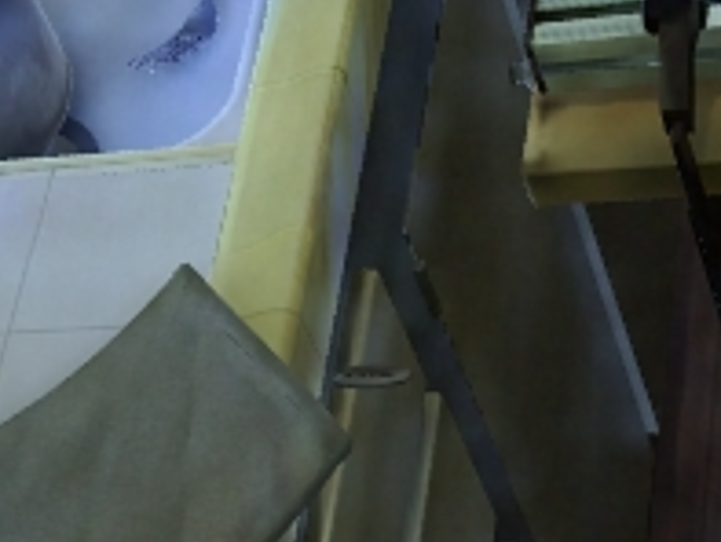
Is the spot at <547, 353> less than 110 cm out from the lens? (yes/no)
no
Relative to the camera, is the spot at <27, 45> farther off than the spot at <320, 261>? (yes/no)
yes
Depth reading at the spot at <613, 327>?
around 210 cm
Is the spot at <477, 250> nearer to the point the photo was taken from than the spot at <243, 360>? (yes/no)
no
In this picture, how far from the camera is the spot at <261, 386>?
around 125 cm
what is distance between the spot at <243, 360> and the spot at <320, 261>
around 11 cm
